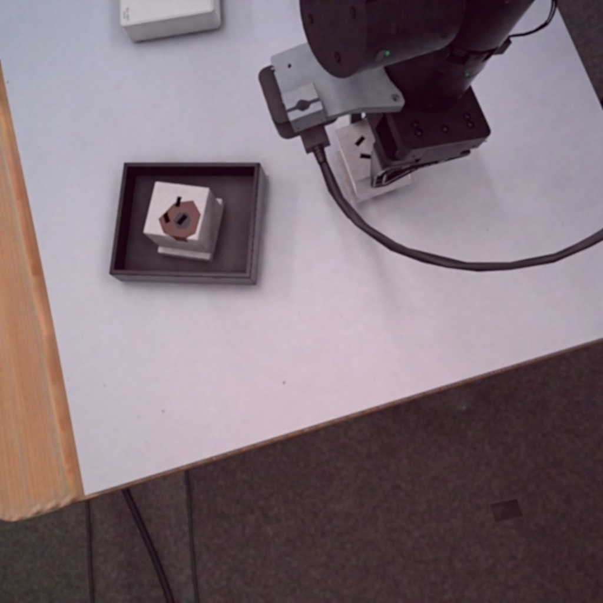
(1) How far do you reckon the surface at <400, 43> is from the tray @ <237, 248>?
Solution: 27.1 centimetres.
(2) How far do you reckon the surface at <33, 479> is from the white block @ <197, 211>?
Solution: 26.9 centimetres.
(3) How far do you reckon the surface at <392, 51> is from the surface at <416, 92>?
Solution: 9.1 centimetres.
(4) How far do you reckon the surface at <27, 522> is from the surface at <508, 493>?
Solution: 82.9 centimetres.
